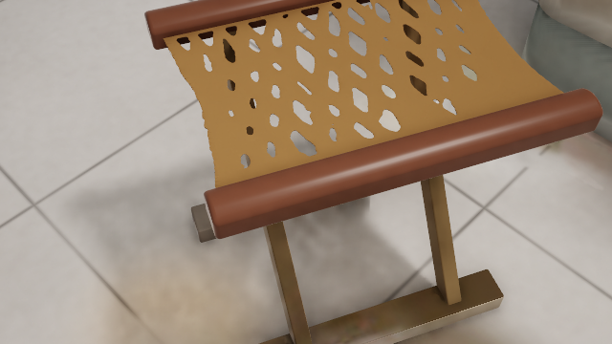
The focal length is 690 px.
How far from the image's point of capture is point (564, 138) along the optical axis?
0.544 metres

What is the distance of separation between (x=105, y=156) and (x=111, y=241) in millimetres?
140

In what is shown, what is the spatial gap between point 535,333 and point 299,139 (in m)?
0.391

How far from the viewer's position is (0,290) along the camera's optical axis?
2.625ft

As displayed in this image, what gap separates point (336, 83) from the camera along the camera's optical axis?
1016 millimetres

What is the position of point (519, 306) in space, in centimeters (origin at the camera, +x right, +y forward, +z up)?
(24.5, 78.9, -15.4)

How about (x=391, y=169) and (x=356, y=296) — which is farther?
(x=356, y=296)

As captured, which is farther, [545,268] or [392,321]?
[545,268]

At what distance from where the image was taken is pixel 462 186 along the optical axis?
2.942ft

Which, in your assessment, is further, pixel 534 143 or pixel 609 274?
pixel 609 274

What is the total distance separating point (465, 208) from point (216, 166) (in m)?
0.449

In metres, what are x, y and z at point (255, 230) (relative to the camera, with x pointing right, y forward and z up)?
(-0.062, 0.853, -0.073)

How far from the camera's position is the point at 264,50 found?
60.3cm

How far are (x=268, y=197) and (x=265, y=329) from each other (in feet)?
1.086

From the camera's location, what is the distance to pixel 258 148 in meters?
0.531

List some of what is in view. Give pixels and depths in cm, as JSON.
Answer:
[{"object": "wooden stool", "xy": [412, 154], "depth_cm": 50.4}]

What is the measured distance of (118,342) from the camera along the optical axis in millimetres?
760

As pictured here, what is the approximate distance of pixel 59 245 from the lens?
0.839m
